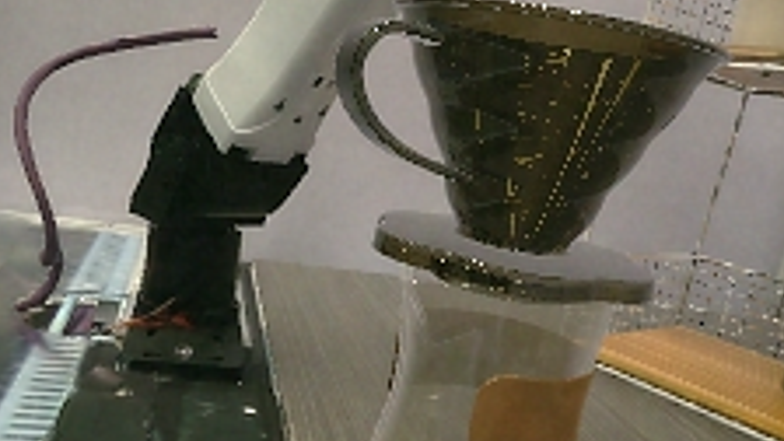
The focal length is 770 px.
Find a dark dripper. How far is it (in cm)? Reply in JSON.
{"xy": [519, 145], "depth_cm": 22.1}
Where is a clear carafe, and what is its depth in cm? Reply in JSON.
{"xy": [505, 407], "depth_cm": 23.5}
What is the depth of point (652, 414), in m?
0.533
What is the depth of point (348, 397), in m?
0.469
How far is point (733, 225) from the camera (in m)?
0.986
